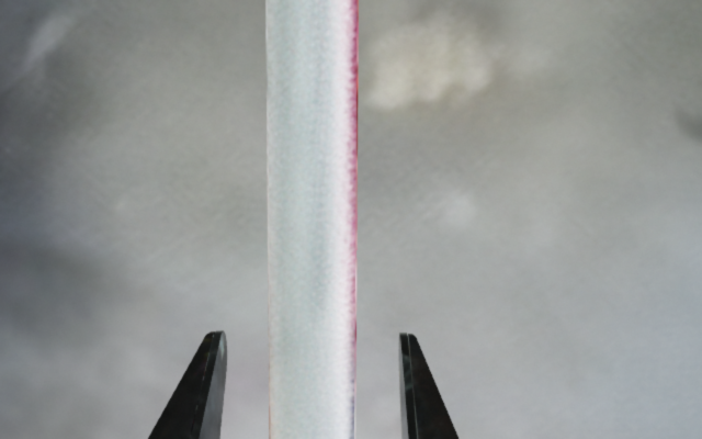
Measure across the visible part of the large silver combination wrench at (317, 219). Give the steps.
Actual span: about 1.4 cm
Endpoints: (267, 219), (357, 219)
Span in pixels = 357 - 267 = 90 px
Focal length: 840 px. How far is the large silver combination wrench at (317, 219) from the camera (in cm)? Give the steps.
Depth = focal length * actual span / span in pixels = 840 * 1.4 / 90 = 13.1 cm
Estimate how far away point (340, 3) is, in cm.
12.6
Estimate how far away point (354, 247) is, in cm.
13.1
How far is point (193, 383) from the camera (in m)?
0.121
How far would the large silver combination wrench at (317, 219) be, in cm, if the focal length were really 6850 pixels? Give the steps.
Depth = focal length * actual span / span in pixels = 6850 * 1.4 / 90 = 106.6 cm
